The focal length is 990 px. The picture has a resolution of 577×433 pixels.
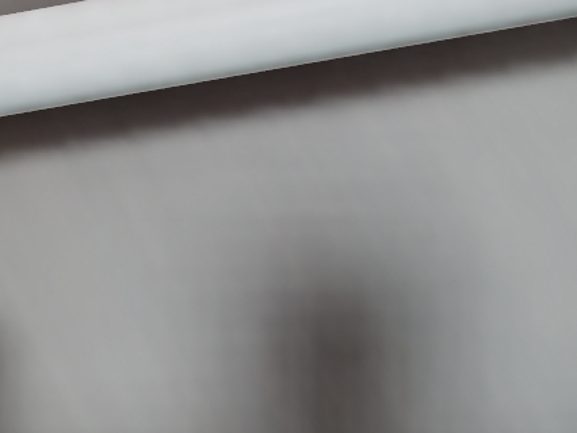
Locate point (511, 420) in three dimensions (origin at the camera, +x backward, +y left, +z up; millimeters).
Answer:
(-135, -30, -28)

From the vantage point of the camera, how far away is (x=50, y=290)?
0.14 metres

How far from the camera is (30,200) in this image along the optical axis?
147mm

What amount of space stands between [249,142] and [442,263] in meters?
0.03

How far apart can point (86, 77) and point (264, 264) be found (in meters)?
0.04

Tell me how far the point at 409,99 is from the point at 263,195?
26 millimetres

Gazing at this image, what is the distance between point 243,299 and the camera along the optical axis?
14.1 centimetres

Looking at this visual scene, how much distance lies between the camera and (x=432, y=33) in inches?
4.61

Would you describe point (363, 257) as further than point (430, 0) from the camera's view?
Yes

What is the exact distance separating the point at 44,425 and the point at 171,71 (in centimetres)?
5.6

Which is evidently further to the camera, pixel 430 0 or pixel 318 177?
pixel 318 177

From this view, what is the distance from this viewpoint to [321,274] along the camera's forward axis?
14.1cm

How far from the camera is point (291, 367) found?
5.48 inches

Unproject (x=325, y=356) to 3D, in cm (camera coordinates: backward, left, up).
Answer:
(-13.9, -0.5, -2.0)

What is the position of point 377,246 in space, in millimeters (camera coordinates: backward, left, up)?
(-141, -13, -4)

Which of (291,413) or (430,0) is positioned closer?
(430,0)

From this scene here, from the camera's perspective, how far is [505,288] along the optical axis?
13.9 cm

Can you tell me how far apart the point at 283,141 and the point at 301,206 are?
10mm

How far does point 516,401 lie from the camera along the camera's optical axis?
136mm

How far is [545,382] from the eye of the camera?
0.447ft
